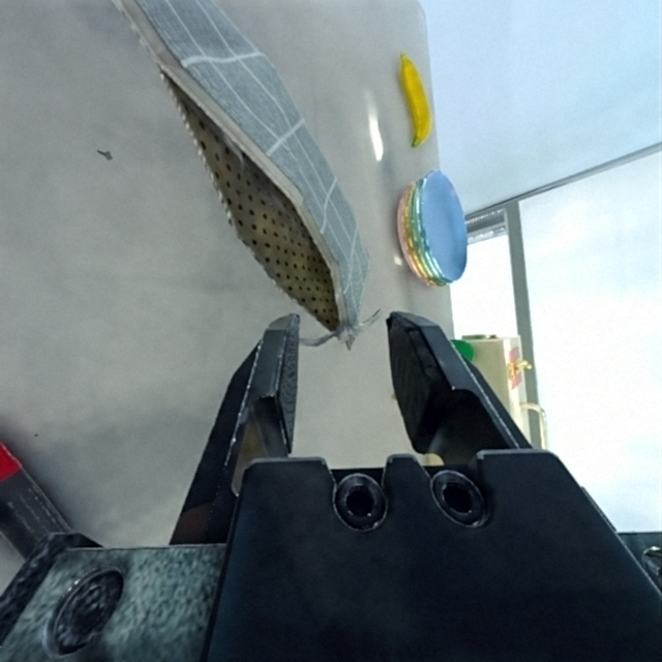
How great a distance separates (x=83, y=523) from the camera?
160 mm

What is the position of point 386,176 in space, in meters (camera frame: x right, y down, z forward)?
(0.096, -0.267, 0.433)

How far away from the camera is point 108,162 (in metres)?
0.181

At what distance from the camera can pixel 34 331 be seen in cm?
15.2

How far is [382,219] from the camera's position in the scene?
1.362ft

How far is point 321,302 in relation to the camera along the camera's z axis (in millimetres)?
191

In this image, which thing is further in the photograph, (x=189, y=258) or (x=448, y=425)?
(x=189, y=258)

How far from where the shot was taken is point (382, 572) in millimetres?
21

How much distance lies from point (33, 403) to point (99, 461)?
53mm

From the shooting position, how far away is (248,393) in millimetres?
55

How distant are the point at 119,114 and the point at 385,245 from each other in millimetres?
338

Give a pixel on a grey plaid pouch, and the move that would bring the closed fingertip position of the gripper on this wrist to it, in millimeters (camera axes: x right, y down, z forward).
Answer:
[272,188], offset (-45, -93, 65)

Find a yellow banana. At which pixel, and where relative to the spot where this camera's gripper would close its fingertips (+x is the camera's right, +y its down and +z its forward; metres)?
[414,82], offset (0.153, -0.467, 0.369)

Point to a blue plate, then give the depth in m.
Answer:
[432, 209], 0.448 m

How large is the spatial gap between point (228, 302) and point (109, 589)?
0.225 metres

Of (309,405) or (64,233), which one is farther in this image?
(309,405)

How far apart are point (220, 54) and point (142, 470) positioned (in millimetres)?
256

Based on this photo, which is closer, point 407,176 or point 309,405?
point 309,405

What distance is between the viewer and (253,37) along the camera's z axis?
27.2 cm

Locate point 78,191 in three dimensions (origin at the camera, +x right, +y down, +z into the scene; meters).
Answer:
(-0.171, -0.094, 0.169)

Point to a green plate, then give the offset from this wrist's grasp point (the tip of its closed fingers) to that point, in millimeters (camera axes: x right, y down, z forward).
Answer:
(420, 245), offset (137, -131, 291)
